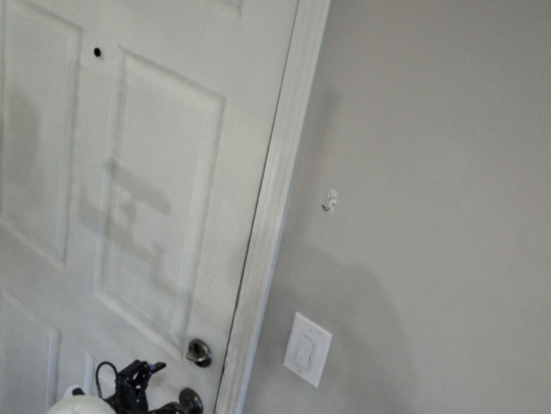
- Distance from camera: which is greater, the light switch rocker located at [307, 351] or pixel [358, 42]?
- Of the light switch rocker located at [307, 351] and pixel [358, 42], the one with the larger depth is the light switch rocker located at [307, 351].
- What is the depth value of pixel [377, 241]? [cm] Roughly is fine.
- The z-distance from the camera to pixel [377, 241] is 115 cm.
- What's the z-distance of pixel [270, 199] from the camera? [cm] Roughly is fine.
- The depth of pixel [270, 199] is 125 cm.
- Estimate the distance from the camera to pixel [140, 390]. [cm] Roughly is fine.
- Pixel [140, 390] has a depth from the camera of 138 cm.
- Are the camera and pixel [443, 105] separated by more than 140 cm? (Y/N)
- N
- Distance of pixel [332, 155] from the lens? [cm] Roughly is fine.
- The distance from the camera to pixel [332, 155] is 115 cm.
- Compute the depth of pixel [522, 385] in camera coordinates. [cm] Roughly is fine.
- Judging by eye, pixel [522, 385] is 106 cm from the camera.
